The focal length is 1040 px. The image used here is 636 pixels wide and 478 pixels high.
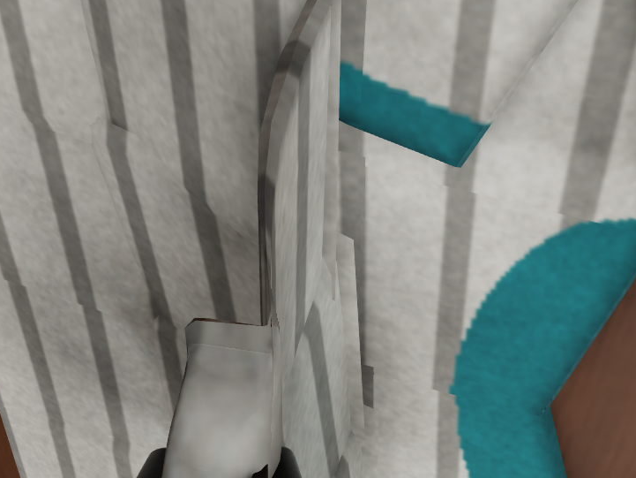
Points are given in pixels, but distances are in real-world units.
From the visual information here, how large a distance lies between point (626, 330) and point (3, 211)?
17.0 centimetres

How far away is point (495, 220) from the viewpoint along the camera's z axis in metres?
0.23

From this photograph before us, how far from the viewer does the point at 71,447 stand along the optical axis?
0.37 meters

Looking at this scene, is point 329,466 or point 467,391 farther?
point 467,391

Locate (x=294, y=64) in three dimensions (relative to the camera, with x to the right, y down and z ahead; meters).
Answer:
(-0.004, -0.026, 0.156)

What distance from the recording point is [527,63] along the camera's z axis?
0.20m

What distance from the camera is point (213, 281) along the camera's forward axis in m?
0.26

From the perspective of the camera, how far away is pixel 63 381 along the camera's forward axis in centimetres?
34.2

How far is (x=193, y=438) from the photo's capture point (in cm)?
11.7

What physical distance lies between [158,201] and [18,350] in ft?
0.38

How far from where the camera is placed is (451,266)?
0.25 metres

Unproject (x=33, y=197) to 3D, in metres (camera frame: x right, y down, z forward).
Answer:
(-0.078, -0.011, 0.283)

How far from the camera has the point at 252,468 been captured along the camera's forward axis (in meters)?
0.12

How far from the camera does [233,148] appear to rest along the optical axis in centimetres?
21.5

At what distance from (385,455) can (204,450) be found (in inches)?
7.81

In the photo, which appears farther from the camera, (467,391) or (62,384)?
(62,384)

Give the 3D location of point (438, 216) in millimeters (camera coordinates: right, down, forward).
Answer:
(28, -5, 240)

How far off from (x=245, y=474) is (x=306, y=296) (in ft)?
0.28

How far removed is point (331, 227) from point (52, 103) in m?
0.09

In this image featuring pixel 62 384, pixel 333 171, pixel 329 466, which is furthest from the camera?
pixel 62 384

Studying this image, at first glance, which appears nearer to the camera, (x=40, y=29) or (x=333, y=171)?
(x=333, y=171)

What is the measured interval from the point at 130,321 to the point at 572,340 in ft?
0.42

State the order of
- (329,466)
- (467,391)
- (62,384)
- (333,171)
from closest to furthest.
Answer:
(333,171)
(329,466)
(467,391)
(62,384)
